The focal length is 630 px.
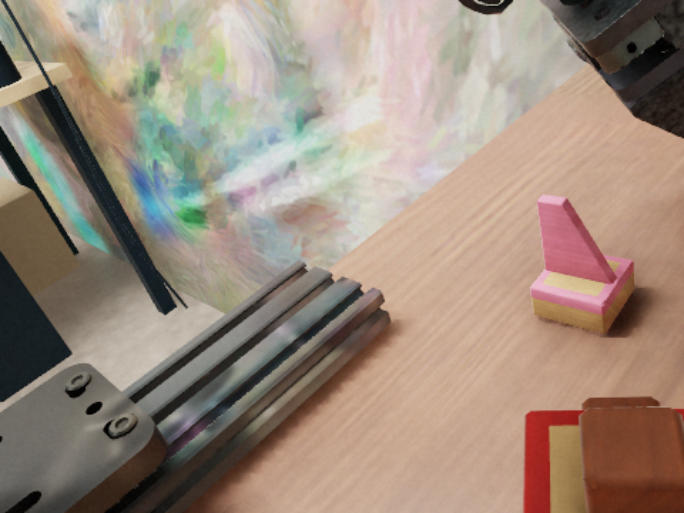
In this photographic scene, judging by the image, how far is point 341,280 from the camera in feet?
0.960

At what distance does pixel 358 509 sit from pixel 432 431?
3.9 cm

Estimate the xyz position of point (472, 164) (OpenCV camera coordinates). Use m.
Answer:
(0.082, -0.058, 0.391)

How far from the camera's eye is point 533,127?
0.410 m

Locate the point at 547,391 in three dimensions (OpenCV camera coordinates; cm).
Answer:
(7.6, 5.0, 22.7)

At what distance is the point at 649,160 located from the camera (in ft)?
1.105

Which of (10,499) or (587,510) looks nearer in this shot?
(587,510)

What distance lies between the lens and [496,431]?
219 millimetres

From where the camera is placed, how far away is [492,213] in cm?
33.8

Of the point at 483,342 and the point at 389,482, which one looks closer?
the point at 389,482

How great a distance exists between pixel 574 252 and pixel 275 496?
14.6 centimetres

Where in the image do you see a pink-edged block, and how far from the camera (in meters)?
(569,284), 0.247 meters

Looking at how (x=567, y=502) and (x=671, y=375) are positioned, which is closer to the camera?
(x=567, y=502)

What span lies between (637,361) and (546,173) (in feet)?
0.518

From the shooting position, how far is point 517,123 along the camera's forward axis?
16.63 inches

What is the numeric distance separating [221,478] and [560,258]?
0.157 m

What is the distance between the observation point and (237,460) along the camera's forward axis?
0.243 m

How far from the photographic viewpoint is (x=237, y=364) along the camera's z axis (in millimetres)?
263
